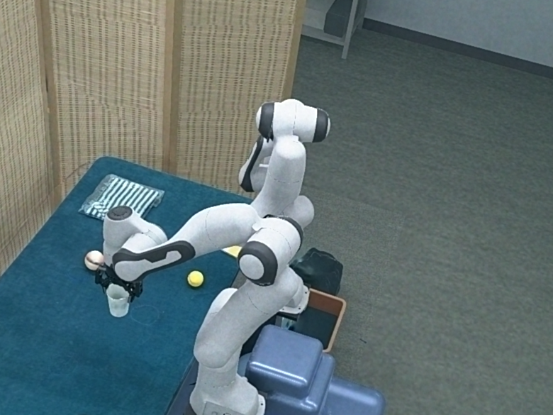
> What's the camera depth reading for the spot at pixel [125, 54] in feet?
It's 11 feet away.
> Do you think the spot at pixel [34, 255] or the spot at pixel [204, 237] is closer to the camera?
Going with the spot at pixel [204, 237].
> What is the distance between the camera and the spot at pixel [210, 56] in feet?
Close to 11 feet.
> Please identify which of the spot at pixel [150, 303] and the spot at pixel [142, 137] is nearest the camera.
The spot at pixel [150, 303] is closer to the camera.
> Tell me the distance between the camera and the spot at pixel [333, 377]. I need it in feet.
Its depth is about 10 feet.
